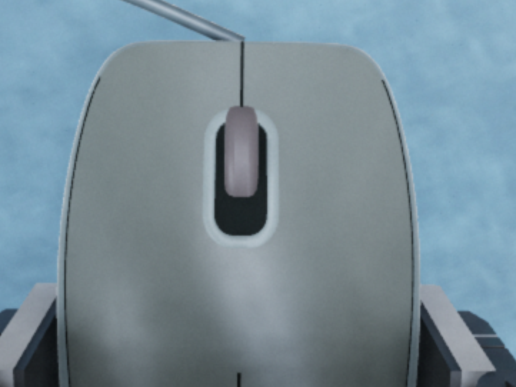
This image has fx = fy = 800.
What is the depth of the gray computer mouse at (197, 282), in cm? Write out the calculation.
True span ~ 5.8 cm
Endpoints: (57, 282), (419, 282)
Span in pixels = 419 - 57 = 362 px
Distance from the camera = focal length * true span / span in pixels = 800 * 5.8 / 362 = 12.8 cm
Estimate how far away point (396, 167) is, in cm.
13.2
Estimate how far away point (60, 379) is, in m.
0.130
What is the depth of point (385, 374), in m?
0.127
